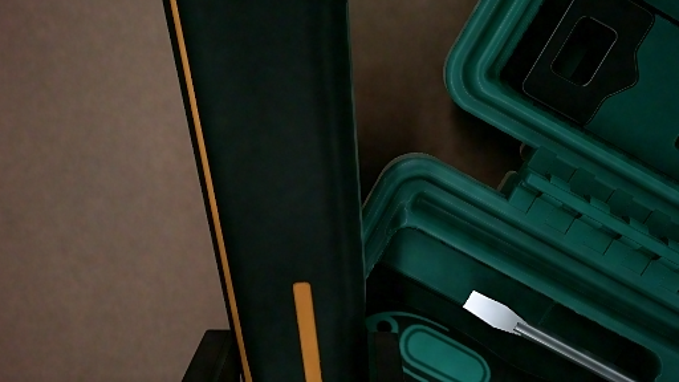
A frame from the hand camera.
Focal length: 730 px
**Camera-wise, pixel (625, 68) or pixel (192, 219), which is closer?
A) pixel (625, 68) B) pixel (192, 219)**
A

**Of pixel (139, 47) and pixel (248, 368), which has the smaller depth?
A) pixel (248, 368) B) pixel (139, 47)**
A

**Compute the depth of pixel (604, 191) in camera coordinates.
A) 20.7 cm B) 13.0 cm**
A

